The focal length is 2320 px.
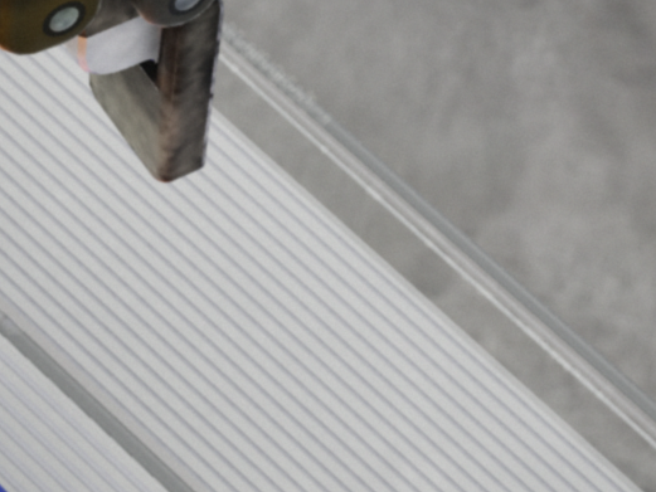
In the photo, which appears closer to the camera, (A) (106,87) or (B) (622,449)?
(A) (106,87)

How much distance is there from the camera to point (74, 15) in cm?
27.8

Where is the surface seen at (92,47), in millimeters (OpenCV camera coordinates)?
(-30, -25, 296)

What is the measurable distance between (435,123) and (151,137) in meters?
0.191

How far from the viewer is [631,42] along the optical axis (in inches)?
20.03

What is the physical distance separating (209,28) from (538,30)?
218 millimetres

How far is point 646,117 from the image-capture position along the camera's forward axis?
504 millimetres

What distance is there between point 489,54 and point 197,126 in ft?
0.657

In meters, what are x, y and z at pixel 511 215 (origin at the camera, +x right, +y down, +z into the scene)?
(0.040, -0.007, 0.501)

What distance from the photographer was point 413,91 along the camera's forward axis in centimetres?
50.9

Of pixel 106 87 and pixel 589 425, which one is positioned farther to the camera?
pixel 589 425

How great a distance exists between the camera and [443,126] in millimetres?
507

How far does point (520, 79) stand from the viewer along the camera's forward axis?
508mm

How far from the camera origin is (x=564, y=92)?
1.664ft

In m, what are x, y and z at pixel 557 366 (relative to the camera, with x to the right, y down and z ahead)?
(0.049, 0.026, 0.492)

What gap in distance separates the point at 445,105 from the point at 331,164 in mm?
28

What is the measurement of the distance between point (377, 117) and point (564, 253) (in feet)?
0.166

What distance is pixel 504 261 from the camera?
499 mm

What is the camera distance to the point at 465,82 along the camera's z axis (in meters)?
0.509

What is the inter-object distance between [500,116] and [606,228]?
1.34 inches
